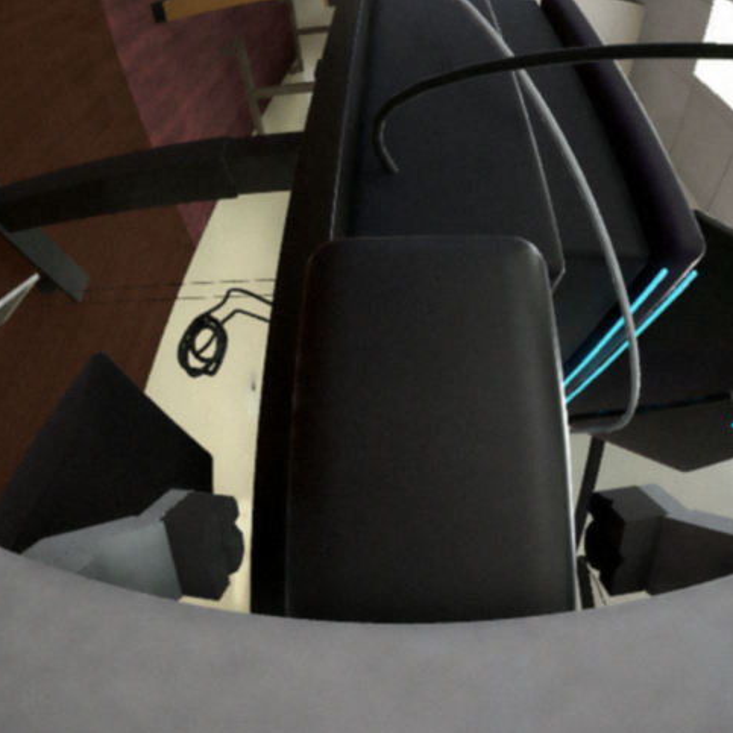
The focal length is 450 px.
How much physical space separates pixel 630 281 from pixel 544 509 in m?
0.190

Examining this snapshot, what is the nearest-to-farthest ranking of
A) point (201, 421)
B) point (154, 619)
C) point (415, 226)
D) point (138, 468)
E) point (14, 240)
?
1. point (154, 619)
2. point (415, 226)
3. point (138, 468)
4. point (14, 240)
5. point (201, 421)

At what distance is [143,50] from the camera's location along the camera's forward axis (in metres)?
1.052

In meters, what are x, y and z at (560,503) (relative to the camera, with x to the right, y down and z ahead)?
(0.031, 0.022, 0.065)

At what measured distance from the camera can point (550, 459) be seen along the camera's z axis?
6.7 centimetres

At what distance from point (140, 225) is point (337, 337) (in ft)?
4.658

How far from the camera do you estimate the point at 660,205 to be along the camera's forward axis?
0.172 metres

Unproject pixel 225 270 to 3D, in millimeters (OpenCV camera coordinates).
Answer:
(-641, -422, 1922)

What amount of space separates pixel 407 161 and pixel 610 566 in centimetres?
15.2

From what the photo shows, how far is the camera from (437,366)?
0.240ft

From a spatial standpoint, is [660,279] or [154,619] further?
[660,279]

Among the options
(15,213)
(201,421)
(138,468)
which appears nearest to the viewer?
(138,468)

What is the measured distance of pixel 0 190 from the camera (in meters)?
0.572

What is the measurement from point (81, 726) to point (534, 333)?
8.1cm

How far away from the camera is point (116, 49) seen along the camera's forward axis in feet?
3.027

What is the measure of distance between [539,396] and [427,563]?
3.2 centimetres

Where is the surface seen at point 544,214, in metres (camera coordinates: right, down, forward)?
(0.064, -0.055, 0.146)

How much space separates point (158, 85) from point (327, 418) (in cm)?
162.1

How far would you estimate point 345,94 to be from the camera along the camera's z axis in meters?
0.155

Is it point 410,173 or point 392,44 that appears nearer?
point 410,173

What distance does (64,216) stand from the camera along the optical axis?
0.605m

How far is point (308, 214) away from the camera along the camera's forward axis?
132 millimetres

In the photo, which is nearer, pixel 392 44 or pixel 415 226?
pixel 415 226
